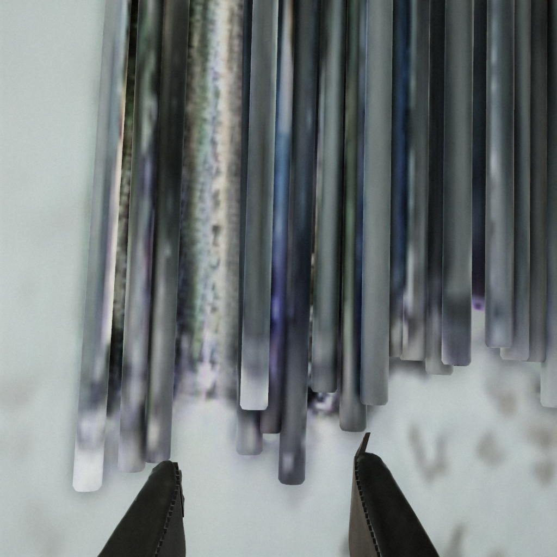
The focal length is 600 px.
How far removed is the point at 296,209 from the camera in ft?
0.52

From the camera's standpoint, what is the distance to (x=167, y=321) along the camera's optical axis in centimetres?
15.3

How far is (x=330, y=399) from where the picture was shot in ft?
0.52

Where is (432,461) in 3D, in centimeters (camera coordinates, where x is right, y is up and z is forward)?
(4.0, -4.8, 15.8)

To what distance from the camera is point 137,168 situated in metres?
0.16

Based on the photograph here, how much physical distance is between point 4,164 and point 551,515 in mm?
173

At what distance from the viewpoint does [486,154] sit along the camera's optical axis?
0.521ft

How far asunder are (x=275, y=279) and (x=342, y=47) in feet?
0.22

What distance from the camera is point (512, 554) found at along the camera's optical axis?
156mm

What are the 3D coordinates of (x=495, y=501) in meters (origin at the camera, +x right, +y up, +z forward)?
(0.057, -0.059, 0.158)

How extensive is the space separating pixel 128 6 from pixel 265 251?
0.257ft

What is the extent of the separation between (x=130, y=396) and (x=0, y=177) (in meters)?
0.07

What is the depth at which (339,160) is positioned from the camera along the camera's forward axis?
16.1 cm

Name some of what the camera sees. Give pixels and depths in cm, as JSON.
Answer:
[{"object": "loose steel rod", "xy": [323, 382], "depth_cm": 15.3}]

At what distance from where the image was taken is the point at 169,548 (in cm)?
8.4
